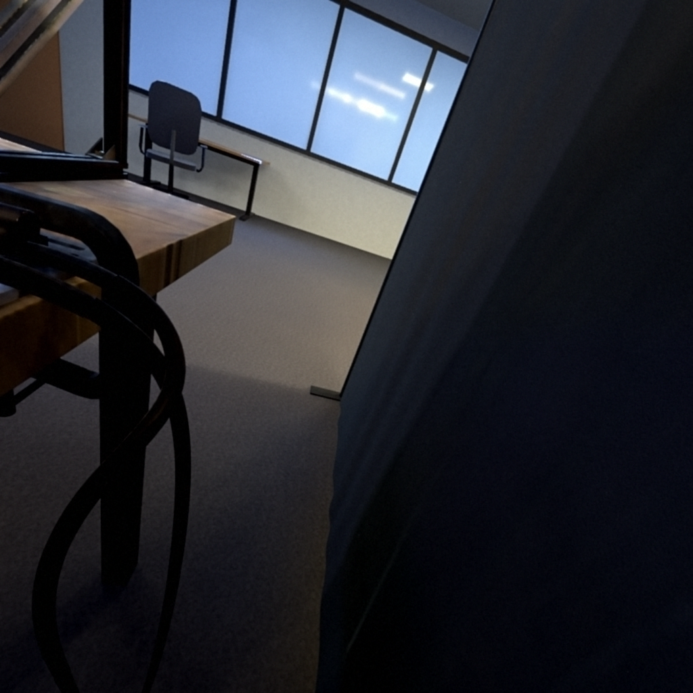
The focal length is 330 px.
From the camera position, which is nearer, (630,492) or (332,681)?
(630,492)

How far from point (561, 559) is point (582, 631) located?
0.04 meters

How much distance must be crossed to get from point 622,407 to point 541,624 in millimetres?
160

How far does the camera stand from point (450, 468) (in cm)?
42.4

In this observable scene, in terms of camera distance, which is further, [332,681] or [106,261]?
[332,681]

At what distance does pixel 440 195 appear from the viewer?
886 mm

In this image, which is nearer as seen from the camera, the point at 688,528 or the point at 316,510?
the point at 688,528

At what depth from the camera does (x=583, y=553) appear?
0.22m

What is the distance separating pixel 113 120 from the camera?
1.258ft

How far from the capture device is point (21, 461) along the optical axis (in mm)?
865

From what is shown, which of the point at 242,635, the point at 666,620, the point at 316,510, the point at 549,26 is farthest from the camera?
the point at 316,510

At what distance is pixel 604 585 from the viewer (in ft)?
0.66

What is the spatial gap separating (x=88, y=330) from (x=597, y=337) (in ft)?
1.16

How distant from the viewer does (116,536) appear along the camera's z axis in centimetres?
63.3

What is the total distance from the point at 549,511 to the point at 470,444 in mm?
147

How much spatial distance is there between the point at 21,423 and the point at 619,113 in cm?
142.3

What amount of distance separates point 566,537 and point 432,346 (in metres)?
0.40

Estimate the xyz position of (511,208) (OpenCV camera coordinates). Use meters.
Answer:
(0.233, -0.195, 0.471)

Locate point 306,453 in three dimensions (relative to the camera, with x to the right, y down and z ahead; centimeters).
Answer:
(-14.5, 38.7, 120.0)

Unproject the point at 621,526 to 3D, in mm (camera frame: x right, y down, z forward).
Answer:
(165, 108, 200)

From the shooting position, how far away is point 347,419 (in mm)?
1232

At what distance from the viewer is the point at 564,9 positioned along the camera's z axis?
0.49m

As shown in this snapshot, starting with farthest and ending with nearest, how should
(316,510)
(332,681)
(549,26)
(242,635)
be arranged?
(316,510) > (242,635) > (332,681) > (549,26)
